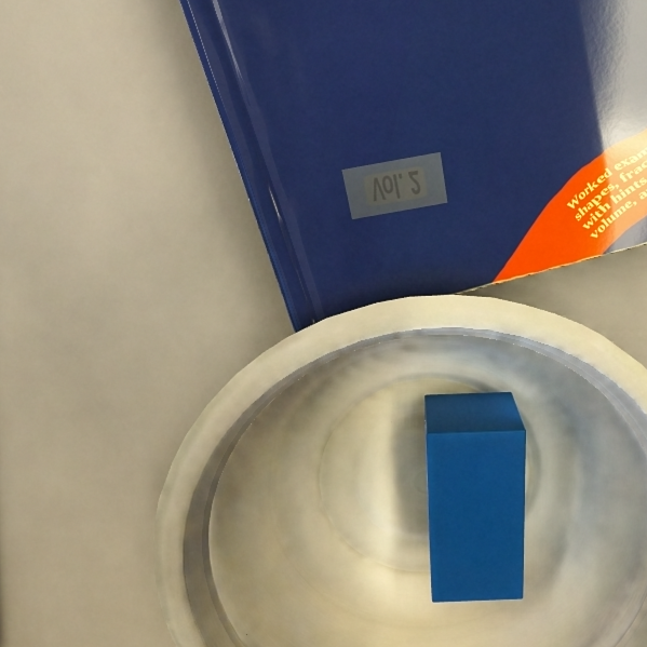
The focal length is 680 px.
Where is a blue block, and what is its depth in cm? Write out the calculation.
Pixel: (481, 446)
Opposite edges: (474, 393), (480, 600)
Span in the image = sqrt((480 - 474)**2 + (600 - 393)**2) = 207 px
Real span ~ 6.6 cm
Distance from the camera = focal length * real span / span in the image = 680 * 6.6 / 207 = 21.7 cm
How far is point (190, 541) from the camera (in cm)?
18.4
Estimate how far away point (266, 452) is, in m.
0.218
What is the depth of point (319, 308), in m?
0.183
